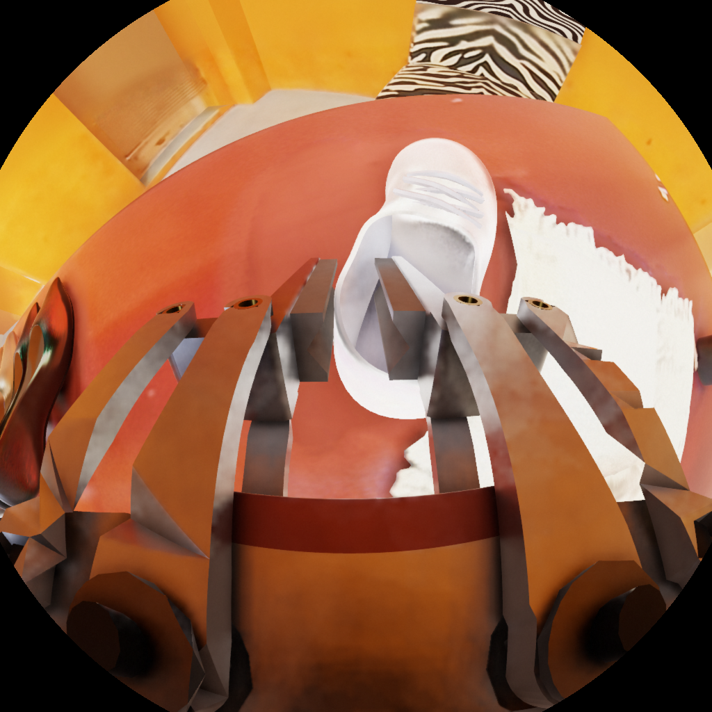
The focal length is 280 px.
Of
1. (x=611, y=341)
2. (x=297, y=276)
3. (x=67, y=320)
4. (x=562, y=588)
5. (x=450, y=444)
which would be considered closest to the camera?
(x=562, y=588)

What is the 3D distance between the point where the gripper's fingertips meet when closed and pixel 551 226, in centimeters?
13.7

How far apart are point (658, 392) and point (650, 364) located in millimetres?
25

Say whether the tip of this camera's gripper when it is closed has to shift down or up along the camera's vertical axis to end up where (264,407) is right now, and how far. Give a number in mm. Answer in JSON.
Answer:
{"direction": "down", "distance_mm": 44}

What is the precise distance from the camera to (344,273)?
0.09 meters

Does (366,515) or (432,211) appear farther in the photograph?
(432,211)

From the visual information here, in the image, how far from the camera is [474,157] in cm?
12.6

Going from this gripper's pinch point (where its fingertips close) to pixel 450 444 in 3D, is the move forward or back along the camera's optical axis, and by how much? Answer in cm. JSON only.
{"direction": "back", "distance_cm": 6.2}

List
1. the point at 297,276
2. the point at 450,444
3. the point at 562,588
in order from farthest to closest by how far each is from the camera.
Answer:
1. the point at 297,276
2. the point at 450,444
3. the point at 562,588

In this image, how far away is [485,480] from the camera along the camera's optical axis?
119mm

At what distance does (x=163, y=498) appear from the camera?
16mm

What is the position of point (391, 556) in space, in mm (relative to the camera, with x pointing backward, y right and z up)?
(-17, 3, -15)

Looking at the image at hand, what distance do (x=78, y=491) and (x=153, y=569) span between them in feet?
0.05

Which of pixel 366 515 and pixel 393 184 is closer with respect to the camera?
pixel 366 515

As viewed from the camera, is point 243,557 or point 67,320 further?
point 67,320

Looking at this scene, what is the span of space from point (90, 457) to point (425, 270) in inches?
5.45

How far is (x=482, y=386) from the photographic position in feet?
0.10

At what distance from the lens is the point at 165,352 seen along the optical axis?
4.0 cm

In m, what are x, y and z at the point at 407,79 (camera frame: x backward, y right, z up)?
(-0.554, 0.165, 0.878)

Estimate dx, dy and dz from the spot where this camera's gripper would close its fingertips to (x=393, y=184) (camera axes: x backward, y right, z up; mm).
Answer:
(-5, 19, 54)

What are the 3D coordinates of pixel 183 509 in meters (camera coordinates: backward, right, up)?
(-0.015, -0.013, -0.011)

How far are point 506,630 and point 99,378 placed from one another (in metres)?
0.06

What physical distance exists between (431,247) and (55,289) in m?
0.36

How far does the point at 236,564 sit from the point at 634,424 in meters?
0.04

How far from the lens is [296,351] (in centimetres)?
6.6

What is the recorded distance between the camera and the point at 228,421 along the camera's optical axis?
0.02 m

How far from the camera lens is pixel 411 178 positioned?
106mm
